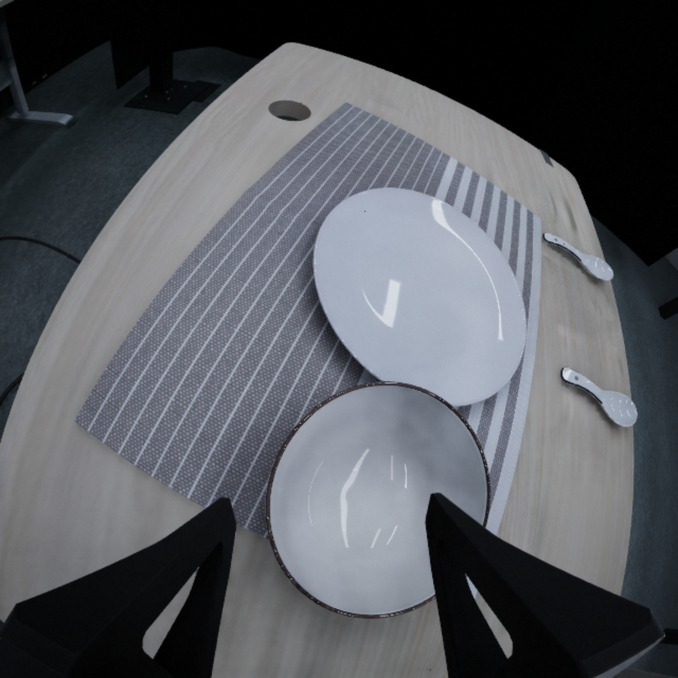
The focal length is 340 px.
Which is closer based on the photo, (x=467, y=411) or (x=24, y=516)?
(x=24, y=516)

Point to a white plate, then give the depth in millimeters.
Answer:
[395, 279], 264 millimeters

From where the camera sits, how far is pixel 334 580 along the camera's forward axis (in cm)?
15.1

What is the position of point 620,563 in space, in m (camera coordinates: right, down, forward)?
(0.317, 0.253, 0.235)

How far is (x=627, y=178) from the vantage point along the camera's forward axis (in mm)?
1062

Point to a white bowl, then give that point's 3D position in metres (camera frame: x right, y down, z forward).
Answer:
(381, 447), at (0.027, 0.068, 0.206)

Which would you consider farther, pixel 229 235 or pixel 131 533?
pixel 229 235

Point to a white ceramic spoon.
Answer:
[616, 408]

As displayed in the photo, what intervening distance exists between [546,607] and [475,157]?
19.66 inches

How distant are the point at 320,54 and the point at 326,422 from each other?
57.0 cm

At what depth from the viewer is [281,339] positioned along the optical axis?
0.23m

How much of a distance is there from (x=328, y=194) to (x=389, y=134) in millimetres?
154

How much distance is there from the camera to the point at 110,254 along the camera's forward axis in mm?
218

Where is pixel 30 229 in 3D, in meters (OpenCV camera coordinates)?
(-1.038, -0.369, 0.782)

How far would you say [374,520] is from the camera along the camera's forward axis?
19.1 centimetres

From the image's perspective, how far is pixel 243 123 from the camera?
1.014 ft

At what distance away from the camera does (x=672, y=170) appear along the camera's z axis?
90.5cm

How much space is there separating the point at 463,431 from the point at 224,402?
5.60 inches

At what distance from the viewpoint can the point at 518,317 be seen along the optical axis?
28.4 cm

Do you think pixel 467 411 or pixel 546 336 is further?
pixel 546 336
